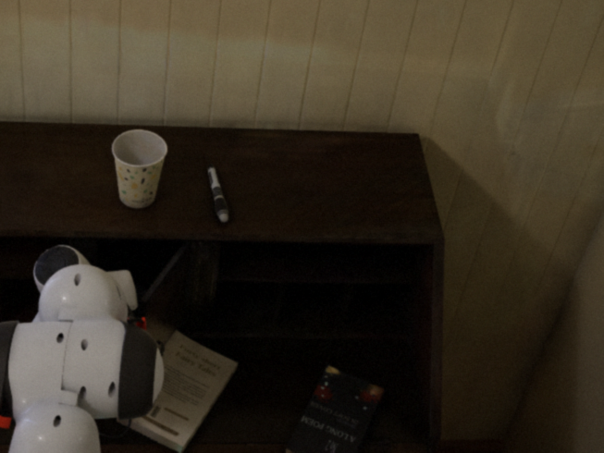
distance camera the white patterned paper cup
Round it. Answer in a sentence.
Answer: The scene depth at the white patterned paper cup is 1.9 m.
How far away from the viewer does the dark compartment door sit? Round it. Answer in a sentence.
Answer: The z-distance from the camera to the dark compartment door is 1.9 m.
